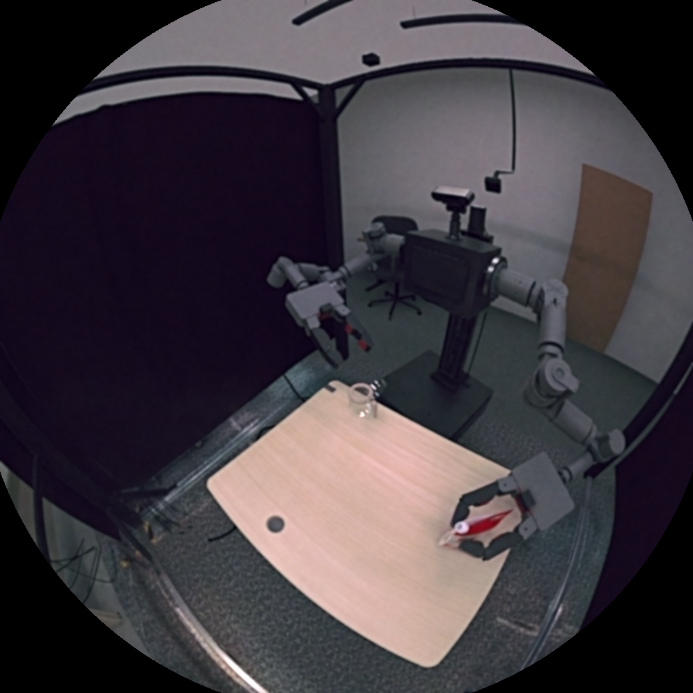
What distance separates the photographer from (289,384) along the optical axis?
1.881 metres

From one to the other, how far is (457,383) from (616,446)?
1.007 m

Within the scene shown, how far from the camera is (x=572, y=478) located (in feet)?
1.237

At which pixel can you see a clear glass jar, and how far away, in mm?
(361, 409), 781 mm

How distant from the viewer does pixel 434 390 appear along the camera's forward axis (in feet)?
4.322

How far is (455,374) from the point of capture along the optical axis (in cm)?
127.4

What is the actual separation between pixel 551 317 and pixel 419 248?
52.2 cm

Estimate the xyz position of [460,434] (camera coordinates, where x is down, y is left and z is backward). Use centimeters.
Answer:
(46.3, -60.3, -119.6)

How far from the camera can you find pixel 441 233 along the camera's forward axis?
86.8 cm

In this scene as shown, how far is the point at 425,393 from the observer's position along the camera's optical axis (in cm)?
130.3

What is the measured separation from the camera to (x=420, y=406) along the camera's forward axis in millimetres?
1234

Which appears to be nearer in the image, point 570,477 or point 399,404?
point 570,477

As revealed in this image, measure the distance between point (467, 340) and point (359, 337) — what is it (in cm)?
60.7

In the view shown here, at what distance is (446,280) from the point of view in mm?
812

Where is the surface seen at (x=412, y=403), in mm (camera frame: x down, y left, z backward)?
(294, -339, -1253)

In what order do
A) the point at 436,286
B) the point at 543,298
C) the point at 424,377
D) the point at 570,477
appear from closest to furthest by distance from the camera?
1. the point at 570,477
2. the point at 543,298
3. the point at 436,286
4. the point at 424,377

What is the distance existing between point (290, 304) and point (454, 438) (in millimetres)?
997

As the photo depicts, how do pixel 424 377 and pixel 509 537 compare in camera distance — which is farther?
pixel 424 377
